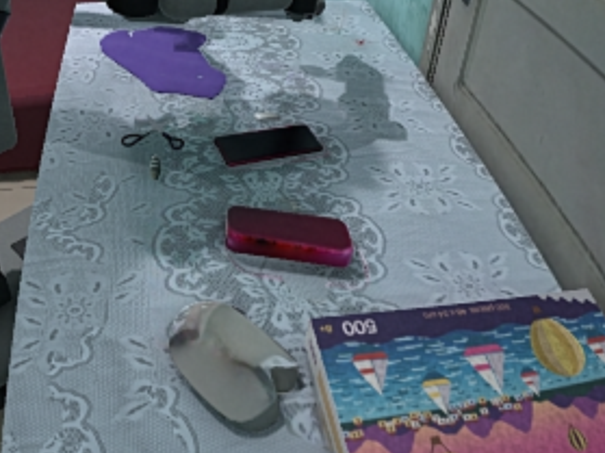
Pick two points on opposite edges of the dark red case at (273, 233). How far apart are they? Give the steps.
Actual span ≈ 17.2 cm
Edge pixels: (225, 227), (353, 244)
Span in the image = √((353 − 225)² + (244 − 227)²) = 129 px
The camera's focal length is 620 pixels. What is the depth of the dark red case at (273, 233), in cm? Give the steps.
Depth = focal length × actual span / span in the image = 620 × 17.2 / 129 = 82.7 cm
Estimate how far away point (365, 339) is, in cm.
68.1
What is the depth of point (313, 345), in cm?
69.1
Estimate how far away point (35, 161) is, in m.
2.073
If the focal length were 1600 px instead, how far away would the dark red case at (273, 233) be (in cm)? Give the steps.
Depth = focal length × actual span / span in the image = 1600 × 17.2 / 129 = 213.3 cm
